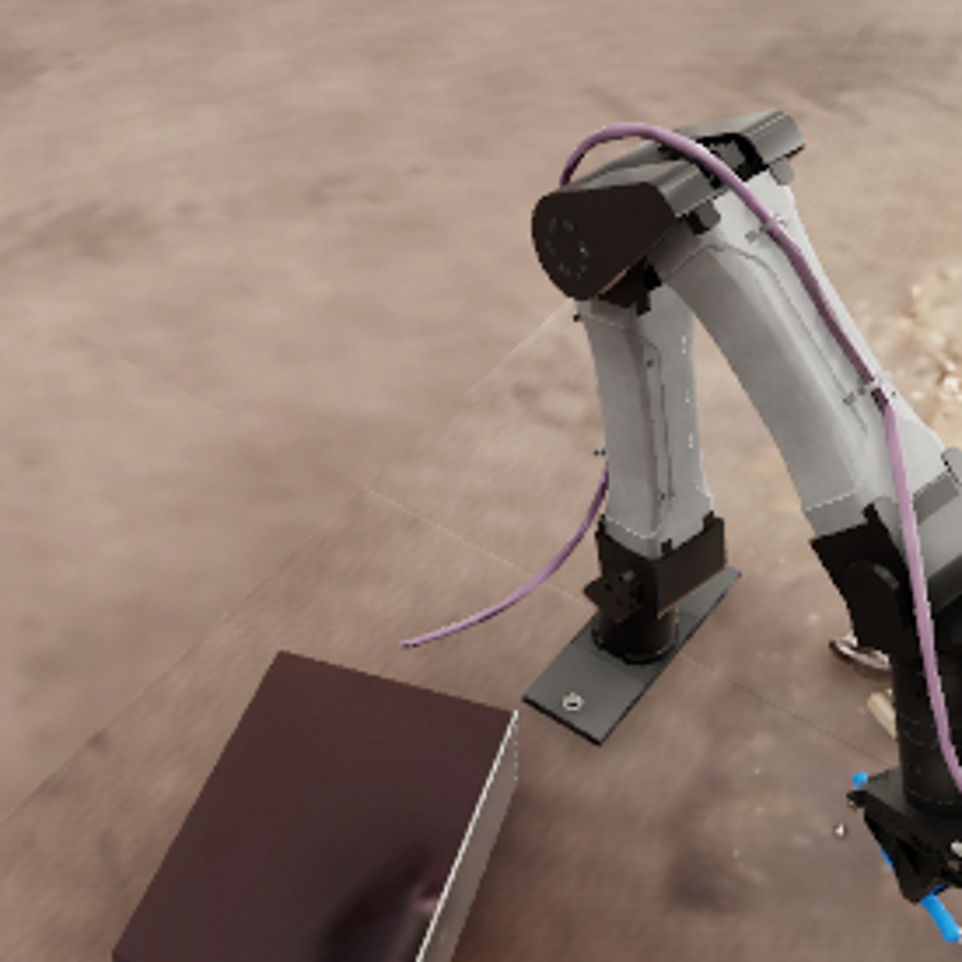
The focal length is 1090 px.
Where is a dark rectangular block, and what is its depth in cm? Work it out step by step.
Position in the image: (365, 781)
Endpoints: (193, 805), (468, 915)
Size in the image = √((468 − 193)² + (915 − 805)²) = 296 px
Actual size ≈ 20.4 cm
Depth = focal length × actual size / size in the image = 1090 × 20.4 / 296 = 75.1 cm
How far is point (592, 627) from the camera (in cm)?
89.0
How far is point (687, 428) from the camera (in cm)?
70.2
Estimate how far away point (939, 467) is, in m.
0.555
